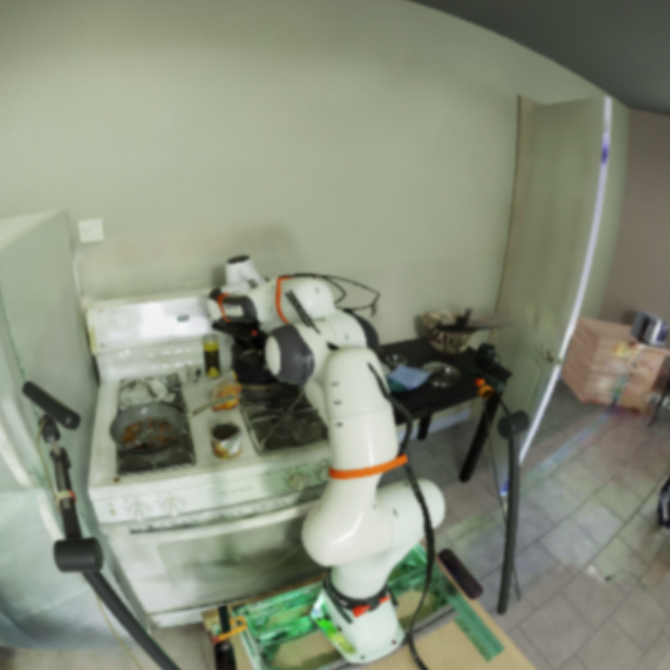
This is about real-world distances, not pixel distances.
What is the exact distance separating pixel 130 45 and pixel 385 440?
1.433m

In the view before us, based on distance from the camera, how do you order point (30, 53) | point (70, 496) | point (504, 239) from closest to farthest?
point (70, 496) < point (30, 53) < point (504, 239)

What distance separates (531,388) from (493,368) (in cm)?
26.4

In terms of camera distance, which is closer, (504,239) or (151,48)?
(151,48)

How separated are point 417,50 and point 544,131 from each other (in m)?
0.792

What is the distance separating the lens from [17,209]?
1022 mm

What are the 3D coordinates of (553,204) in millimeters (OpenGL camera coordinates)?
(1096, 610, -1691)

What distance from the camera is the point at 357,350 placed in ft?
2.061

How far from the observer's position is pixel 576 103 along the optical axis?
1.337m

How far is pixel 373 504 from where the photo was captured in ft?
1.911

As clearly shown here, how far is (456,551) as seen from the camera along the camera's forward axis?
67.33 inches

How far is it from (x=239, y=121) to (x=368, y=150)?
56.6cm

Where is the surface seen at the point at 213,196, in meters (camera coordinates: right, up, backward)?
(-0.441, 0.515, -1.354)

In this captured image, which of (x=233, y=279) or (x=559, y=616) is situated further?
(x=559, y=616)

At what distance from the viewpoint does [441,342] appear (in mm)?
1852

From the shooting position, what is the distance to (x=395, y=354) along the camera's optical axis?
6.370 feet

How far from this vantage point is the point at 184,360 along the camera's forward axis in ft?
4.438
